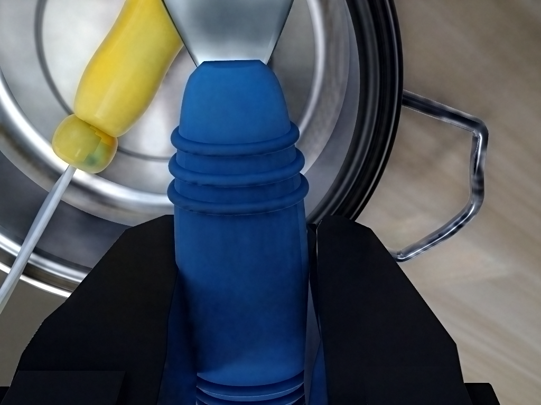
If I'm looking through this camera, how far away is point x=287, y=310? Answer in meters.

0.081

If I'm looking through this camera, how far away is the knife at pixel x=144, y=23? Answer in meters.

0.081

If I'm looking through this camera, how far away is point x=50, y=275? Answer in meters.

0.117

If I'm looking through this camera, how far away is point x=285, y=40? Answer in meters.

0.115

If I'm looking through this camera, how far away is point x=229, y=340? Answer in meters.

0.083

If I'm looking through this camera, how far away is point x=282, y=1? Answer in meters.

0.068

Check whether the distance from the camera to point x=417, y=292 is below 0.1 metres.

yes

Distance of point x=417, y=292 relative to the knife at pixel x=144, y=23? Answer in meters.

0.058

